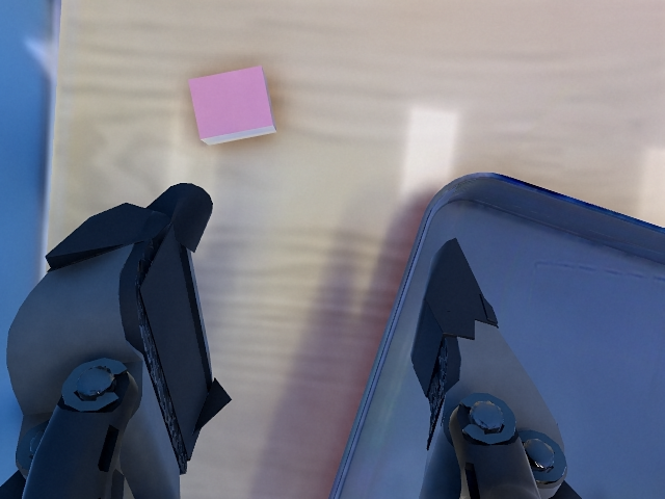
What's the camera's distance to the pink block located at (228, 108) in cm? 21.0
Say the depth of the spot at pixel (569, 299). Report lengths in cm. 22.7
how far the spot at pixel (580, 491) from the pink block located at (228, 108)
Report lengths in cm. 22.0
